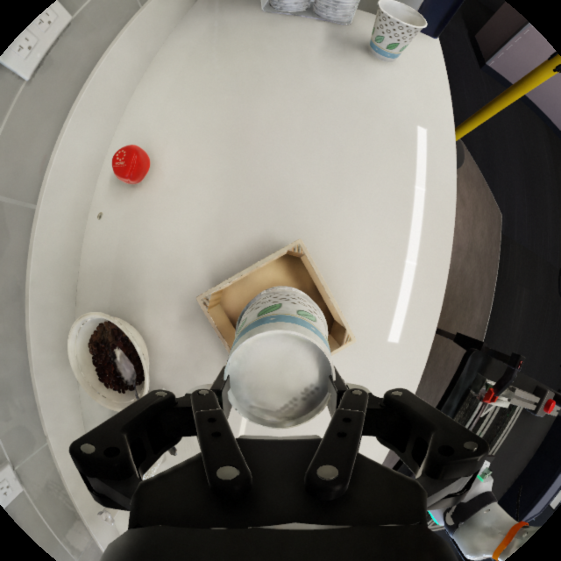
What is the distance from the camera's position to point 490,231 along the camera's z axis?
118.7 centimetres

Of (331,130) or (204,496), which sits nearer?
(204,496)

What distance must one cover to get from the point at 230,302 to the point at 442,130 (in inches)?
18.15

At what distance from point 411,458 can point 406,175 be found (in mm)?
366

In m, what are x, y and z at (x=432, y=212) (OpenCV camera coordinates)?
(0.235, -0.105, 0.323)

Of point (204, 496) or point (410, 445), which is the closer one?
point (204, 496)

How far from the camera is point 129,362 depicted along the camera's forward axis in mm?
291

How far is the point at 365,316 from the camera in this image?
0.33 metres

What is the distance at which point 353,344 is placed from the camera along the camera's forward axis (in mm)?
331

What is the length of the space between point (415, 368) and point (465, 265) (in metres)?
1.26

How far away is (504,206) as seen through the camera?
1180mm

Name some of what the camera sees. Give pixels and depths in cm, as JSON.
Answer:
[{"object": "single paper cup", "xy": [392, 39], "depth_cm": 24.1}, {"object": "white bowl", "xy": [90, 323], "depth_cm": 29.3}, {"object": "coffee beans", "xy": [101, 366], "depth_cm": 30.0}]

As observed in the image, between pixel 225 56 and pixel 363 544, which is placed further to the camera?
pixel 225 56

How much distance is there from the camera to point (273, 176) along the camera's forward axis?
31.8 cm

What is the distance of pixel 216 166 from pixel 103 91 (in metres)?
0.25

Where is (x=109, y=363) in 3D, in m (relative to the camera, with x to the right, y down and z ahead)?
(-0.260, 0.126, 0.298)

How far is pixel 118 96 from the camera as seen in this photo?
0.28 m

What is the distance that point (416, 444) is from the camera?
7.4cm
